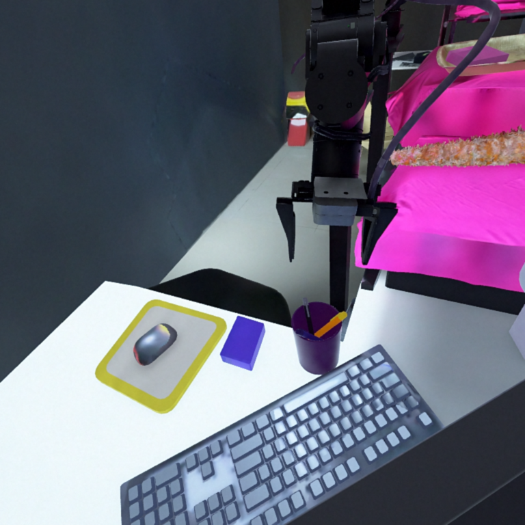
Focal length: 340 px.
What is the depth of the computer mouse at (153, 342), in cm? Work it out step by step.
True size ≈ 5.1 cm
Edges: (145, 333), (162, 353)
Size in pixels = √((162 − 145)² + (353 − 333)²) = 26 px
Distance = focal length × true size ÷ size in pixels = 340 × 5.1 ÷ 26 = 66.7 cm
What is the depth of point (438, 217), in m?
0.598
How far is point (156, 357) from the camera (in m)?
0.632
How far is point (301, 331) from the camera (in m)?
0.500
